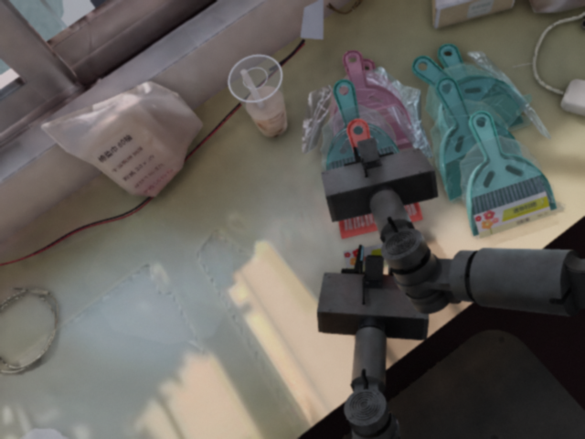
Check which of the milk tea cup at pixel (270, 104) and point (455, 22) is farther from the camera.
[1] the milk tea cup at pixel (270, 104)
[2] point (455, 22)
2
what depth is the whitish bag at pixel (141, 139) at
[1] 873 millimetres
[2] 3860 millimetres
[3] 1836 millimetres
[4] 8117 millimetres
1
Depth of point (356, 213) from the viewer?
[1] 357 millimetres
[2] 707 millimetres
2
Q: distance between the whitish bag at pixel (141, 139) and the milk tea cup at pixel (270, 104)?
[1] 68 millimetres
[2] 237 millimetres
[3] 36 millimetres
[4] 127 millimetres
2
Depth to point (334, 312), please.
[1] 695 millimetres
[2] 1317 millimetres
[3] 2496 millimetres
1
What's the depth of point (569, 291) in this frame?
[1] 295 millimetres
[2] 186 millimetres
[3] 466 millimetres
3
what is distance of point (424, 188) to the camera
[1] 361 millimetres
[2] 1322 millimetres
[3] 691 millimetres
3
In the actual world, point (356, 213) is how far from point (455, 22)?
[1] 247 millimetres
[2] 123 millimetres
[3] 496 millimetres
3
